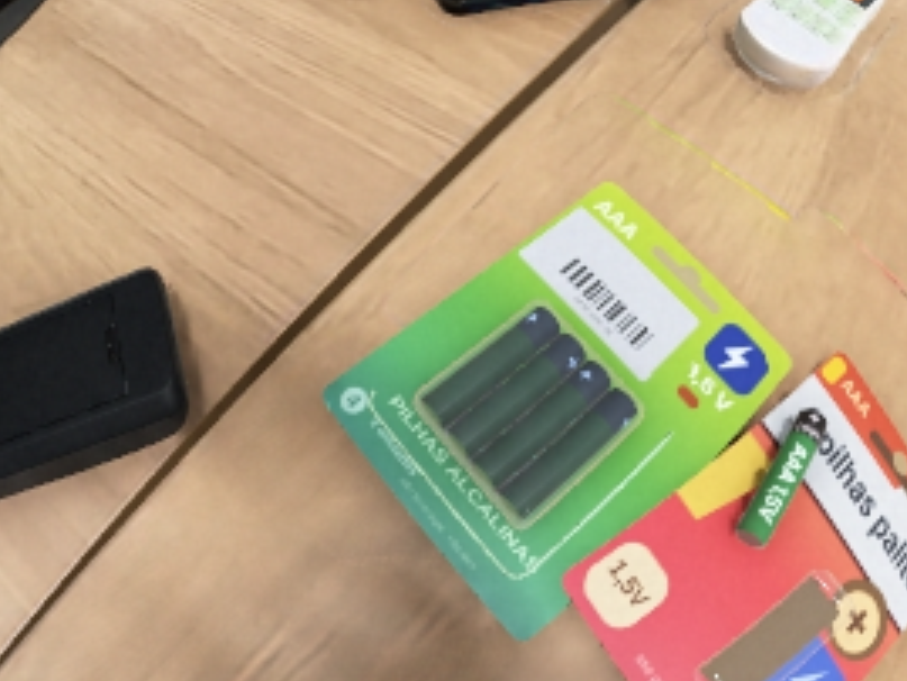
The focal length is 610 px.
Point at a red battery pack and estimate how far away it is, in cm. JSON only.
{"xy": [679, 628], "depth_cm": 13.6}
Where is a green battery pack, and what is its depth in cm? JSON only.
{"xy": [527, 439], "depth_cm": 15.0}
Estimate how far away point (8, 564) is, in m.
0.143
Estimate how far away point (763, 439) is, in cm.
15.9
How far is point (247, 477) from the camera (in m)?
0.159
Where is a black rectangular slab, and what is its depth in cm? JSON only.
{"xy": [8, 382], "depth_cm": 14.6}
